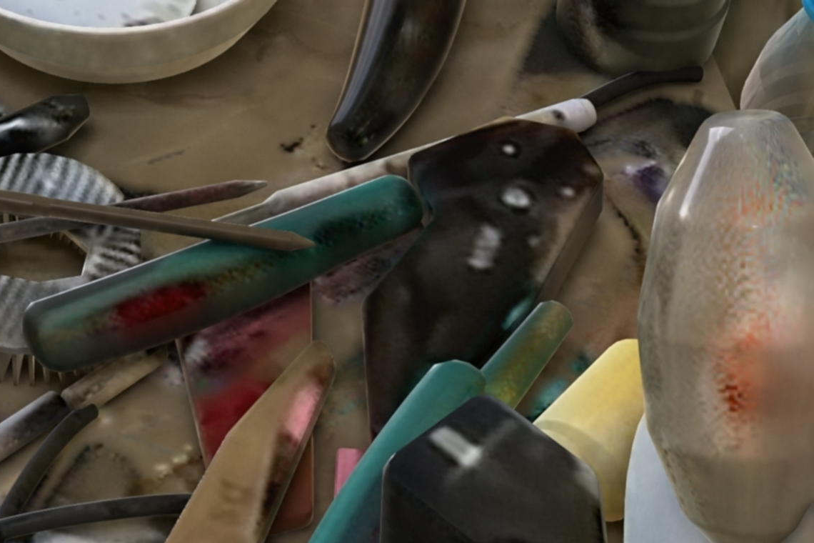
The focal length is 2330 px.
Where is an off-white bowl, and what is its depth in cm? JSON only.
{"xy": [133, 53], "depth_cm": 71.1}
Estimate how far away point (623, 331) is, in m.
0.711
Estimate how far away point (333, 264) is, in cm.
68.8
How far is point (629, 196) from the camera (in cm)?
74.4
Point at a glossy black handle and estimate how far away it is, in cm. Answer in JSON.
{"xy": [418, 28], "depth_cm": 73.9}
